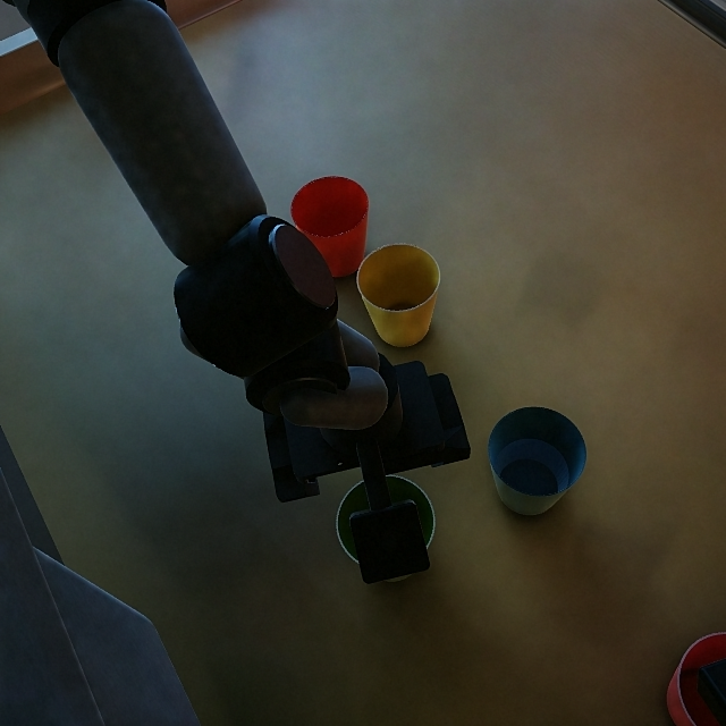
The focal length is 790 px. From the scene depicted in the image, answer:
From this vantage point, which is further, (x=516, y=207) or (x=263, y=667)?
(x=516, y=207)

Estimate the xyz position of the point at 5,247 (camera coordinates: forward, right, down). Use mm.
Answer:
(905, -413, -133)

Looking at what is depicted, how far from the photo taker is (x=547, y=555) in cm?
67.7

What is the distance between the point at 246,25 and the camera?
3.475ft

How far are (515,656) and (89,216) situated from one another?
26.20 inches

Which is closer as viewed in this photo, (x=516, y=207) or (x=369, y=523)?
(x=369, y=523)

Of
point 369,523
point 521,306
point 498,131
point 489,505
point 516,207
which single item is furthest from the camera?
point 498,131

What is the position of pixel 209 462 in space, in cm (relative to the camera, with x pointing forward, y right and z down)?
(74.9, -14.7, 9.5)

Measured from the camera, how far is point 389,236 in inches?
33.92

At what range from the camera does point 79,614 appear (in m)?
0.407

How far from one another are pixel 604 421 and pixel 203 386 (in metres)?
0.391

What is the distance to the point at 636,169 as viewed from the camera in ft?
2.871

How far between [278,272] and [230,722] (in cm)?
43.7

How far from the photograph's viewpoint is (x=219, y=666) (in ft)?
2.155

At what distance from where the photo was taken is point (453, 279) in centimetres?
82.6

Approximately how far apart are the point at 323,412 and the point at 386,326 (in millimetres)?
331

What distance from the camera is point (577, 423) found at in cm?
73.3
